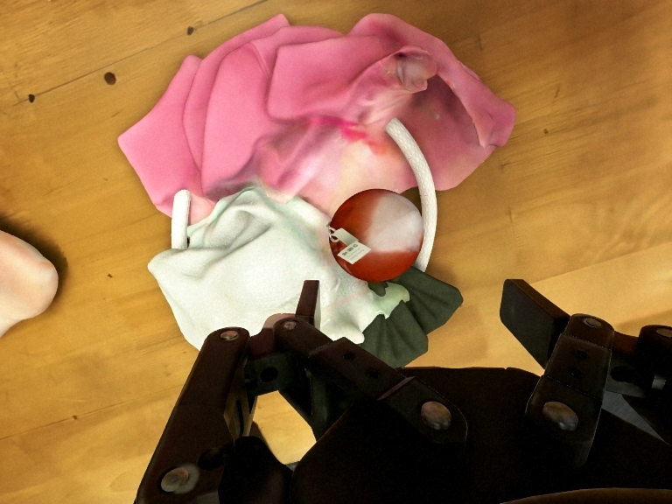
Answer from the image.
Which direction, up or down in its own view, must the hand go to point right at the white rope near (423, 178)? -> up
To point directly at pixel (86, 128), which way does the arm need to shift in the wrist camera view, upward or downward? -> up
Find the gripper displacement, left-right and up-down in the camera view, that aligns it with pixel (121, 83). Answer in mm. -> 213 left; 112 up
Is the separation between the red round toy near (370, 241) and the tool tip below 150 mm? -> Yes
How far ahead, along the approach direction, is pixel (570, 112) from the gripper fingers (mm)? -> 153
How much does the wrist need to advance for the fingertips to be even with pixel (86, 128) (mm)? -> 147
